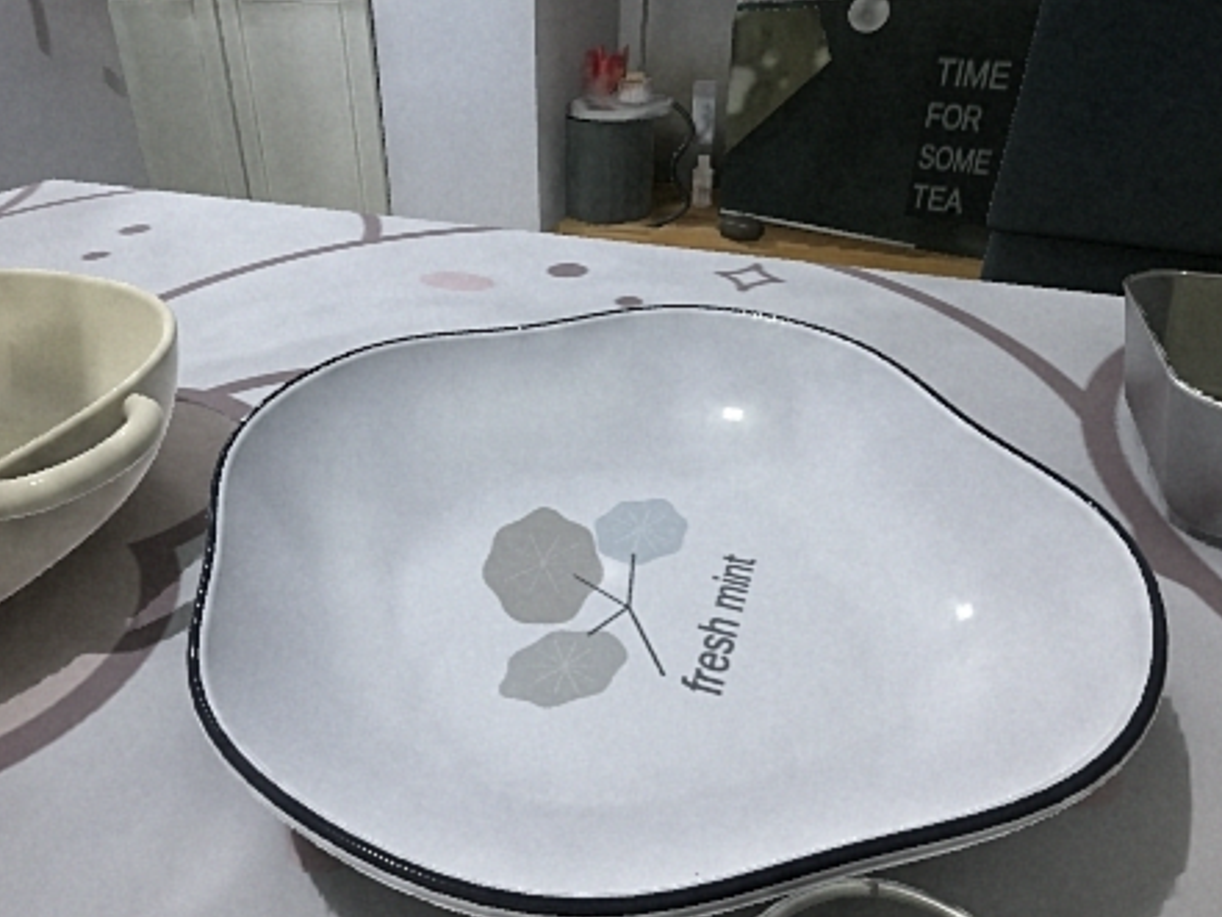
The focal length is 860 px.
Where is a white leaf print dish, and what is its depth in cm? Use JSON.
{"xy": [746, 522], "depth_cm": 23.4}
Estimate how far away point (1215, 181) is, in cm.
79.5
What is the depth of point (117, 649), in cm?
20.6
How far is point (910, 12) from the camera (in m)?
1.649
